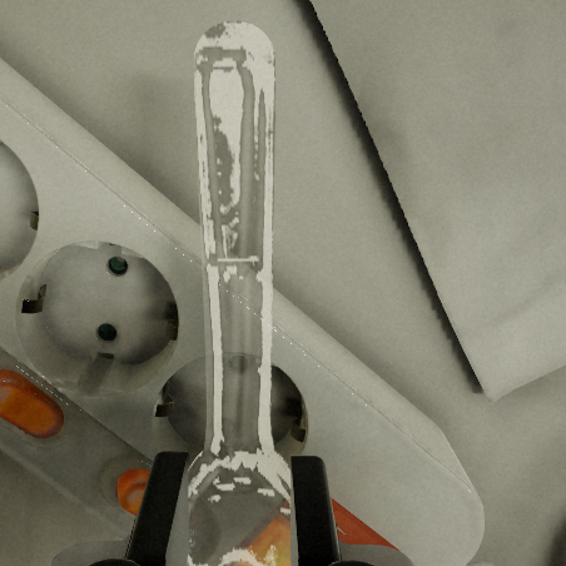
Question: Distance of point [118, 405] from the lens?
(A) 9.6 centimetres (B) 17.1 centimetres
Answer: B

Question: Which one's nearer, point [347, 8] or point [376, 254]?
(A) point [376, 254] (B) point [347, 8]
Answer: B

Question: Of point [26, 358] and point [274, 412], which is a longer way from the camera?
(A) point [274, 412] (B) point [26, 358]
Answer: A

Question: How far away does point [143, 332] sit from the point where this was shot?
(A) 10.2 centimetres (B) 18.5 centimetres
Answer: B

